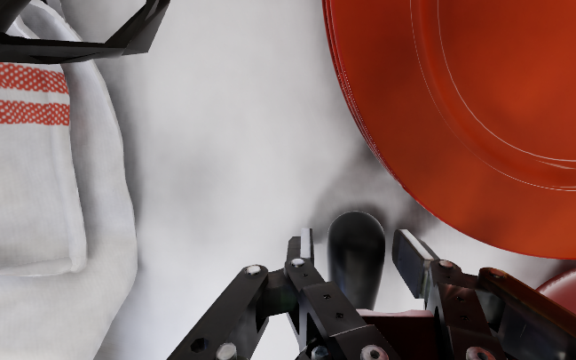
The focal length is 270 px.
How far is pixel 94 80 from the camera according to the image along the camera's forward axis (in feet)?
0.44

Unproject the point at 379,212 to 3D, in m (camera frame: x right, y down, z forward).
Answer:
(0.055, 0.019, 0.159)

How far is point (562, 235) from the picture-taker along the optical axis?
0.12 metres

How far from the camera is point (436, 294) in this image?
94 mm

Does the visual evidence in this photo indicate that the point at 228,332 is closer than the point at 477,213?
Yes

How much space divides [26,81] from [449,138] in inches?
7.25

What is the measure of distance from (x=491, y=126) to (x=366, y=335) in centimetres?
12.1

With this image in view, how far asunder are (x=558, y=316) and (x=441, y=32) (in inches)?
4.67

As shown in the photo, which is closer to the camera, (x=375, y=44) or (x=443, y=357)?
(x=443, y=357)

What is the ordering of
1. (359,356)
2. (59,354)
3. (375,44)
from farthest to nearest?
(59,354) > (375,44) > (359,356)

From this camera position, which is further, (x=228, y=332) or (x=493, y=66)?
(x=493, y=66)

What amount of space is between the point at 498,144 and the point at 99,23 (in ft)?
0.67

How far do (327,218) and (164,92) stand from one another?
0.11 m

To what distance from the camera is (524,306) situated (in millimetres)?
89

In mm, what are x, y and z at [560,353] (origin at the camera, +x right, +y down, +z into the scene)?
(86, 55, 79)

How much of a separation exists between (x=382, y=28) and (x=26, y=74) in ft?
0.49

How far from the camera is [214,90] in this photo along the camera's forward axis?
146 millimetres

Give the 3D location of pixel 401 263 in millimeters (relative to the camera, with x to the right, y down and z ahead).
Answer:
(63, 46, 145)

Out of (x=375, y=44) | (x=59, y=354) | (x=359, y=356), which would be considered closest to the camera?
(x=359, y=356)

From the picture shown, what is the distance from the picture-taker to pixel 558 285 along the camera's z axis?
0.15 meters

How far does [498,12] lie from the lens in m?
0.12

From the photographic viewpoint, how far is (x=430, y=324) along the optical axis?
0.274 feet

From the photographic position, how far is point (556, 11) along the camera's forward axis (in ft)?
0.38
